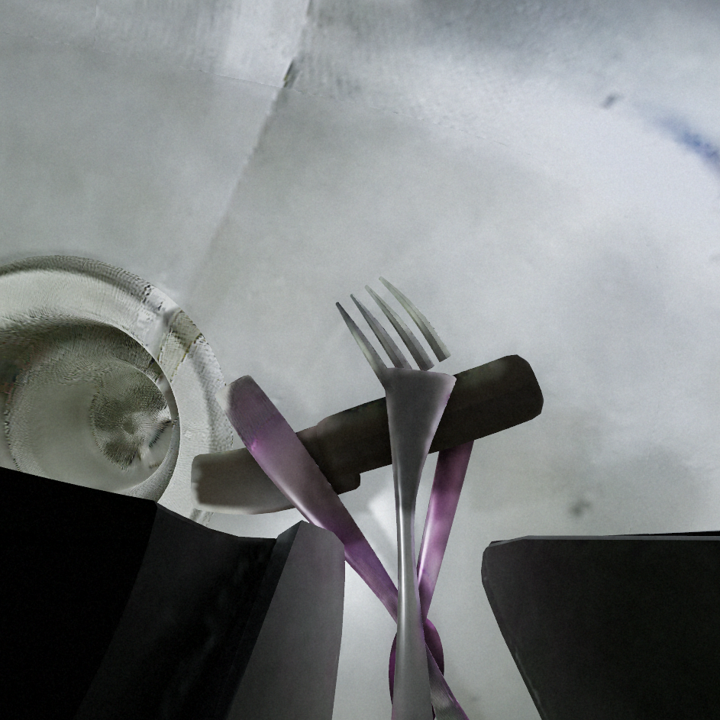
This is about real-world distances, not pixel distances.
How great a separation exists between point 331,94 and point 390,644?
187 mm

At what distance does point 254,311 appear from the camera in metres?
0.110

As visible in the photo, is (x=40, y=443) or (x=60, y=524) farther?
(x=40, y=443)

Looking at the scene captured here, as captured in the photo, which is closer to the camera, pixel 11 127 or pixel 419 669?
pixel 419 669

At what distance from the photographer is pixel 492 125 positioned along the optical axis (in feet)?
0.362

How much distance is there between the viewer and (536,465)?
93 millimetres

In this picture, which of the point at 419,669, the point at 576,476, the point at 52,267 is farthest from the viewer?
the point at 52,267

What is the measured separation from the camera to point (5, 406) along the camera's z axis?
12.4 centimetres

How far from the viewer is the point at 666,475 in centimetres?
8.9

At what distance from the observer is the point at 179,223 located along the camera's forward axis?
0.115 m

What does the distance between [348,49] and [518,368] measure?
114mm

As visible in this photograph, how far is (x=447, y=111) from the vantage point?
112 millimetres

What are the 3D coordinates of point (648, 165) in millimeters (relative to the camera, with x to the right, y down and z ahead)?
(91, -57, 105)

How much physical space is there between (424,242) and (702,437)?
11.0 cm

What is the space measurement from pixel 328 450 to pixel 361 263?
6.4cm

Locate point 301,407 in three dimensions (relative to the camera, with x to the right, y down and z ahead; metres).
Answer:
(-0.021, 0.020, 0.103)

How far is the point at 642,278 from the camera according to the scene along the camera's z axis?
0.101 m
